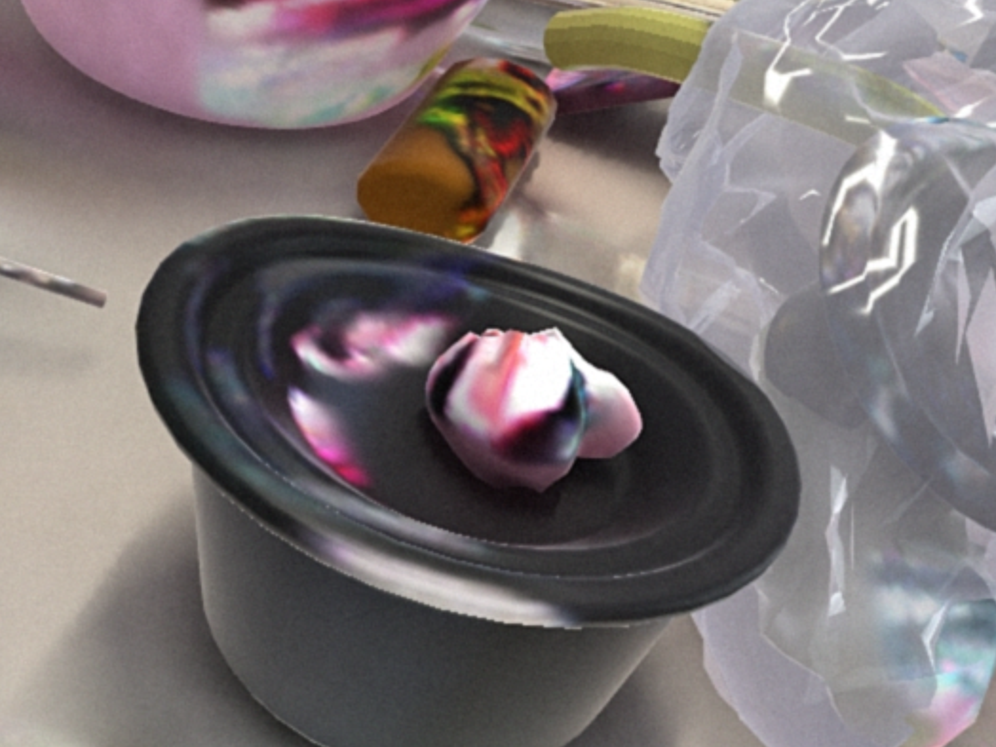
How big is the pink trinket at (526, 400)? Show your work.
Actual size ~ 2.9 cm
Edges: (476, 334), (572, 462)
Size in pixels = sqrt((572 - 476)**2 + (462 - 334)**2) = 160 px
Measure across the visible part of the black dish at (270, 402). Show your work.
Actual size ~ 8.7 cm
Edges: (157, 416), (718, 603)
Size in pixels = sqrt((718 - 157)**2 + (603 - 416)**2) = 591 px
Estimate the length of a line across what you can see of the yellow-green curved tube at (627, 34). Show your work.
Actual size ~ 1.9 cm
Edges: (624, 69), (631, 5)
Size in pixels = sqrt((631 - 624)**2 + (69 - 5)**2) = 64 px
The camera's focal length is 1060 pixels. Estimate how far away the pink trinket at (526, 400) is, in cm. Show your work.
Distance from the camera = focal length * actual size / size in pixels = 1060 * 2.9 / 160 = 19.2 cm
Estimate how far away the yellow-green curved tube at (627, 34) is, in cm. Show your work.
Distance from the camera = focal length * actual size / size in pixels = 1060 * 1.9 / 64 = 31.5 cm
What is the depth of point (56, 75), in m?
0.377
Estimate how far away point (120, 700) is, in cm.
20.1
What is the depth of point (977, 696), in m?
0.213
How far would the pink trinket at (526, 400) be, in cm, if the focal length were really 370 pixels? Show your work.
Distance from the camera = focal length * actual size / size in pixels = 370 * 2.9 / 160 = 6.7 cm
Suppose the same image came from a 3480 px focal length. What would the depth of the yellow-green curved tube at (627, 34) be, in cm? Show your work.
Distance from the camera = focal length * actual size / size in pixels = 3480 * 1.9 / 64 = 103.3 cm
